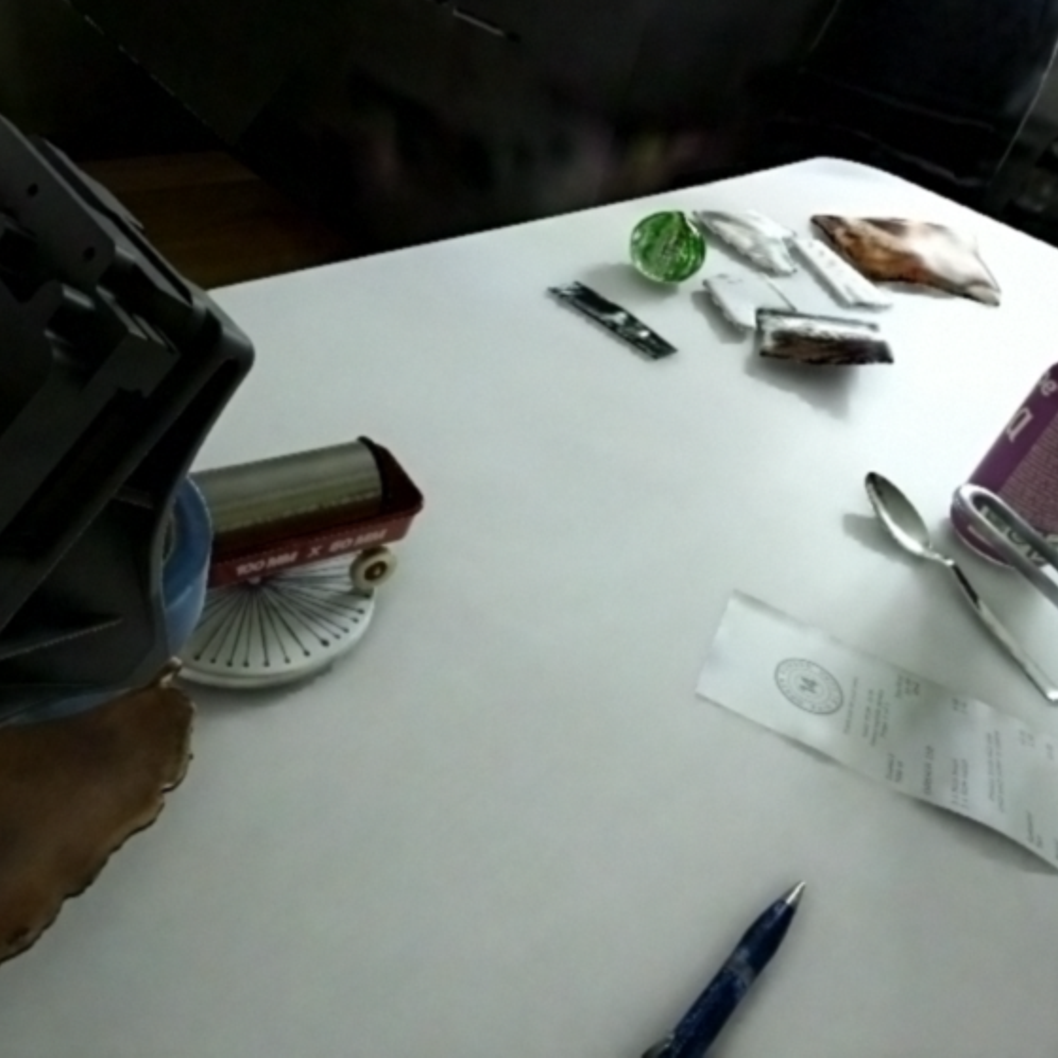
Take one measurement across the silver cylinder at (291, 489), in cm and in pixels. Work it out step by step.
True size: about 3.1 cm
Edge pixels: (283, 455), (301, 532)
Size in pixels = sqrt((301 - 283)^2 + (532 - 455)^2) = 79 px
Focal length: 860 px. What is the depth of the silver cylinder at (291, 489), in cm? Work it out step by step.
Distance from the camera = focal length * true size / size in pixels = 860 * 3.1 / 79 = 33.7 cm
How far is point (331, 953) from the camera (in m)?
0.27
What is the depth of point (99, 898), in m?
0.27
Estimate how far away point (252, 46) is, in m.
0.10
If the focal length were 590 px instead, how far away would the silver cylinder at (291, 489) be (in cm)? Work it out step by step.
Distance from the camera = focal length * true size / size in pixels = 590 * 3.1 / 79 = 23.2 cm
